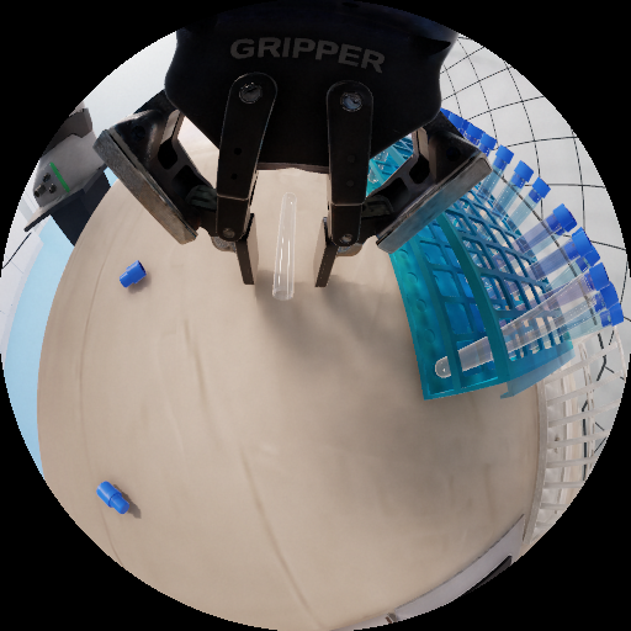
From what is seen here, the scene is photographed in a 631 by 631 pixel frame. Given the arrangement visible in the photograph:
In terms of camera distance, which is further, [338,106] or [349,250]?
[349,250]

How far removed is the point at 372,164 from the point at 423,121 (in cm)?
15.4

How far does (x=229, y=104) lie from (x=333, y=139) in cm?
3.0

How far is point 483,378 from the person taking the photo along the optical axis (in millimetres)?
87

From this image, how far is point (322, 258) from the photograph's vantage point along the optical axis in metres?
0.102

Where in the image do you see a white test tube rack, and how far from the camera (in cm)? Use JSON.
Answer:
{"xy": [546, 397], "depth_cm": 11.6}

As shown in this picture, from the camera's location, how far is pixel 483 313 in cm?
7.3

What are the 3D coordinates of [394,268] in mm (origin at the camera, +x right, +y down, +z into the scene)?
(58, -34, 149)

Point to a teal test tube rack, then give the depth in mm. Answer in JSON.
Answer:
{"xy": [436, 305], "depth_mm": 105}

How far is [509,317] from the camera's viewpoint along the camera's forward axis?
7.0 cm

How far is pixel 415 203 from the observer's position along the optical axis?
70mm

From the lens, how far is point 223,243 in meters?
0.093

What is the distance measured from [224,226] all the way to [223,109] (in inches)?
1.82

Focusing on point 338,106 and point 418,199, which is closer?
point 338,106

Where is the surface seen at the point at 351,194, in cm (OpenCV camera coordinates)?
(1.2, -3.9, 6.3)

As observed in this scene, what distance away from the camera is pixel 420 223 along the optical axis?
7.4 cm

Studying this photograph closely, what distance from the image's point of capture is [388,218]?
7.9 cm

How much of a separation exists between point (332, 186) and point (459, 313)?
136 mm

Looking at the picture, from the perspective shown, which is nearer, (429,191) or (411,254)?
(429,191)

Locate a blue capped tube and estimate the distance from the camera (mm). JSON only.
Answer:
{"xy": [519, 215], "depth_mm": 103}
